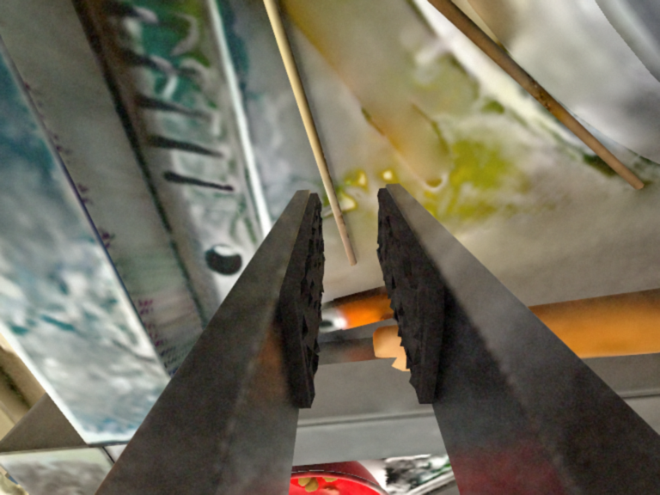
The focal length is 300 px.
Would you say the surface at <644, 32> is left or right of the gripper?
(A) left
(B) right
B
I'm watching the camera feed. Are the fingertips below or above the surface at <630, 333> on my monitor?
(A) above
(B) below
A
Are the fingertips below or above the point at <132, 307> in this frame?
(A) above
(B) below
A
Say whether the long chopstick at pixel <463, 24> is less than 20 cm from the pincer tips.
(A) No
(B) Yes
B
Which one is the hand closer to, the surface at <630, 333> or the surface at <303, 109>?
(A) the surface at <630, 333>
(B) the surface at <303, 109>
B
